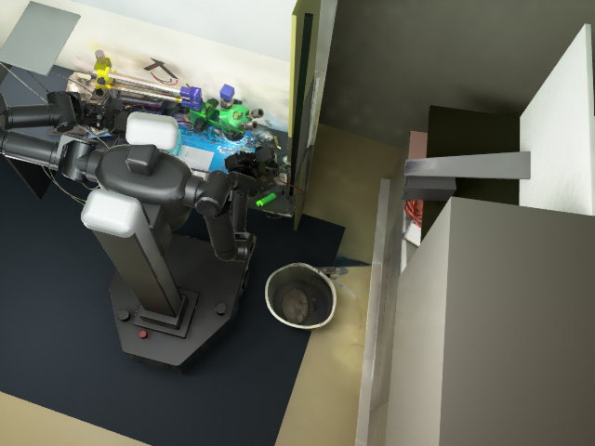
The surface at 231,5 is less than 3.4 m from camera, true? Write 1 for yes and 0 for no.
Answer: 1
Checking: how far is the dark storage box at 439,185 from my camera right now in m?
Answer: 2.50 m
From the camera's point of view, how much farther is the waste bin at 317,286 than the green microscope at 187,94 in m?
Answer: 0.81 m
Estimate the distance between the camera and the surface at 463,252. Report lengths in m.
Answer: 1.87 m
